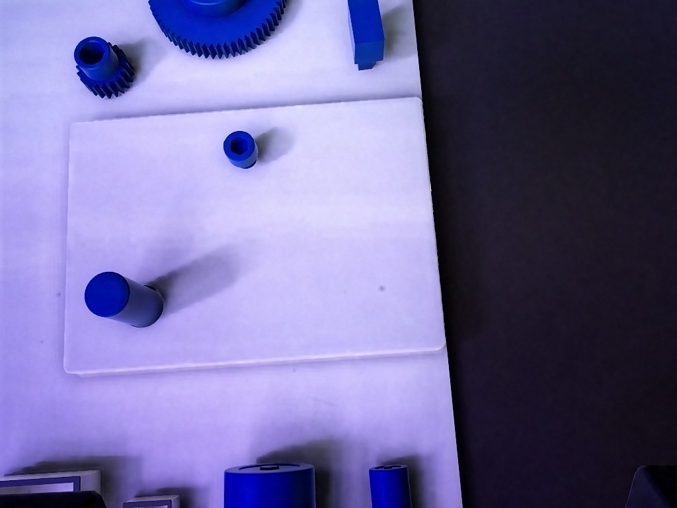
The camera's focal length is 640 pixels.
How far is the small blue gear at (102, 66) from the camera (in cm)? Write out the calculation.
True span ≈ 2.3 cm
Endpoints: (83, 83), (122, 50)
Span in the image = √((122 − 83)² + (83 − 50)²) = 51 px
Depth = focal length × true span ÷ span in the image = 640 × 2.3 ÷ 51 = 28.9 cm
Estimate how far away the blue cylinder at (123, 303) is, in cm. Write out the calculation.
True span ≈ 1.6 cm
Endpoints: (118, 321), (130, 279)
Span in the image = √((130 − 118)² + (321 − 279)²) = 44 px
Depth = focal length × true span ÷ span in the image = 640 × 1.6 ÷ 44 = 23.3 cm
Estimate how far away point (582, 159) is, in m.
0.282
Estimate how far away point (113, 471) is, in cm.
25.4
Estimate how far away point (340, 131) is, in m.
0.267
